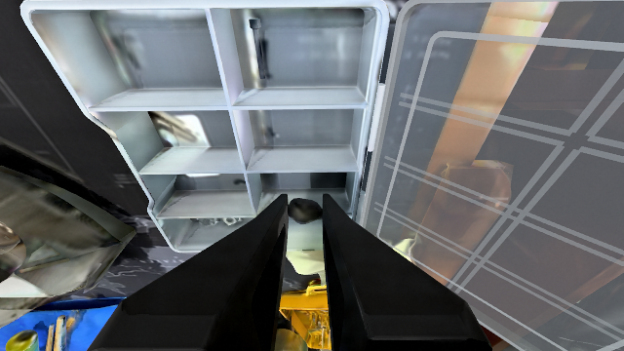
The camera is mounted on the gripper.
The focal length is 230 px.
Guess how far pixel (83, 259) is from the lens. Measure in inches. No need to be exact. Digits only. 6
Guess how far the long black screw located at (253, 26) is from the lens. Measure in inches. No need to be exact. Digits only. 3
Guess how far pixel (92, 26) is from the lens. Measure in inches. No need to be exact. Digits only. 4
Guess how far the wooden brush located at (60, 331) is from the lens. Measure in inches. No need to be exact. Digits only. 8
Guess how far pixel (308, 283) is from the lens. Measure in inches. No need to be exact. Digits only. 9
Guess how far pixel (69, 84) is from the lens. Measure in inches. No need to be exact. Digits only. 3
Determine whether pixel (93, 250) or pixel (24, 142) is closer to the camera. pixel (24, 142)
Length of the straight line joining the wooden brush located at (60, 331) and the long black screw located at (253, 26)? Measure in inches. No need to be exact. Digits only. 12
